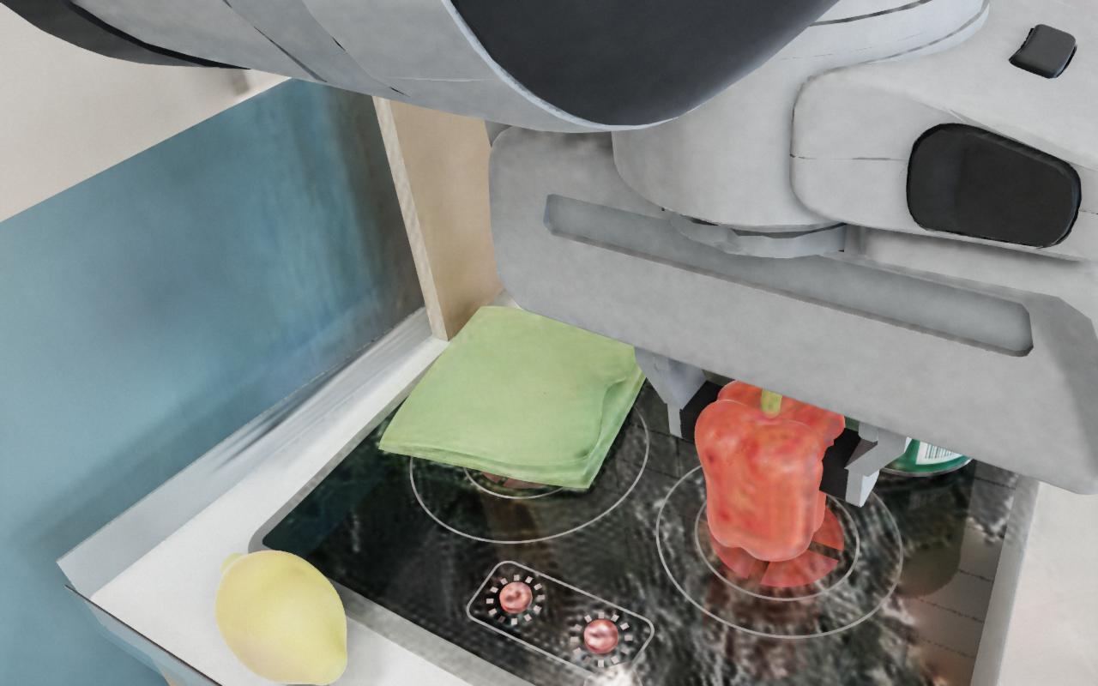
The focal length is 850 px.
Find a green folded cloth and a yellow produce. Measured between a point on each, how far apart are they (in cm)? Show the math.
Green folded cloth: at (523, 406), depth: about 37.9 cm
Yellow produce: at (261, 609), depth: about 28.6 cm
Gap in the image plane: about 10.6 cm
Depth gap = 37.9 - 28.6 = 9.3 cm
Total distance = sqrt(gap in the image plane^2 + depth gap^2) = sqrt(10.6^2 + 9.3^2) = 14.1 cm
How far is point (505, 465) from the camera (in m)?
0.36
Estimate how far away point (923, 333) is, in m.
0.21
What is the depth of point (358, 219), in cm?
49.2
